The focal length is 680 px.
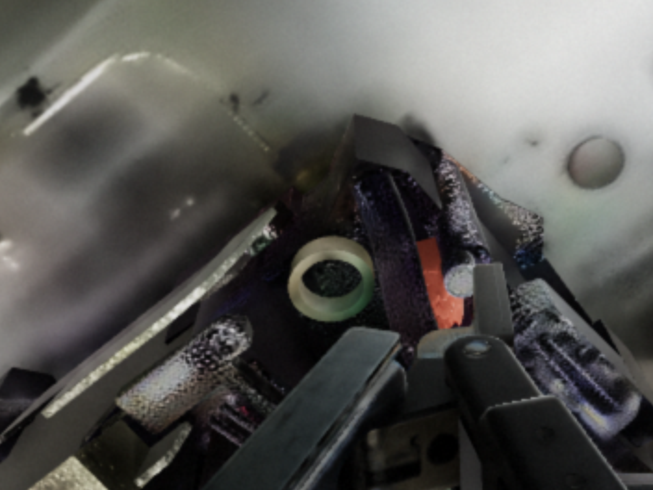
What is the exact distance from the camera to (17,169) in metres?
0.316

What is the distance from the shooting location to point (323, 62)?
0.287 meters

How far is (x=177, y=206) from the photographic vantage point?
1.065 feet

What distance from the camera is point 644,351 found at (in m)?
0.368

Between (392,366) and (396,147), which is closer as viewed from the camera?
(392,366)

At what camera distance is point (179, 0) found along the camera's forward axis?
276mm

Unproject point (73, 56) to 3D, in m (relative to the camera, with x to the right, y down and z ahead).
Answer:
(-0.100, -0.077, 0.289)

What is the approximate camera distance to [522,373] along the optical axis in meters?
0.110

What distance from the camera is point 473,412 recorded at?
104 mm

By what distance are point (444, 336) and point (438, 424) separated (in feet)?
0.074

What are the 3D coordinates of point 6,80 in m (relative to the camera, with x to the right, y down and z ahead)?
(-0.126, -0.068, 0.296)

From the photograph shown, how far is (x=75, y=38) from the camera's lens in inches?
11.24

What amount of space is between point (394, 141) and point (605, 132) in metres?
0.105

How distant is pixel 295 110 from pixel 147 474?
0.478ft

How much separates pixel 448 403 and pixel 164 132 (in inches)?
8.77
